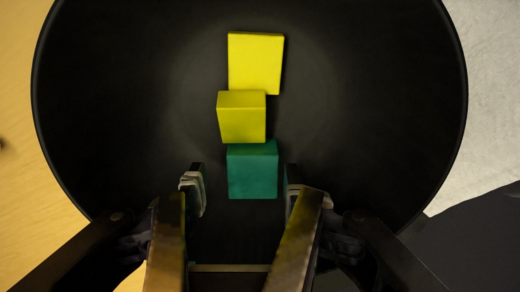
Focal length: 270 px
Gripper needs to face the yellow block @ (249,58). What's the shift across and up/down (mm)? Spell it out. Four millimetres to the right and sixty-six millimetres up
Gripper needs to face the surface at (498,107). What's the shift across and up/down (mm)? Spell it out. One hundred sixty-one millimetres to the right and thirty-five millimetres up
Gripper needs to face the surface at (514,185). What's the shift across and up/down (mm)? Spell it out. Two hundred thirty-one millimetres to the right and forty-six millimetres down
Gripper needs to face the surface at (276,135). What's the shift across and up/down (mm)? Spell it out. Twenty millimetres to the right and fifteen millimetres up
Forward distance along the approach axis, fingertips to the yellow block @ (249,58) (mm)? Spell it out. Ten millimetres
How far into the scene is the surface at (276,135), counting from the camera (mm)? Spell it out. One hundred seventy-seven millimetres
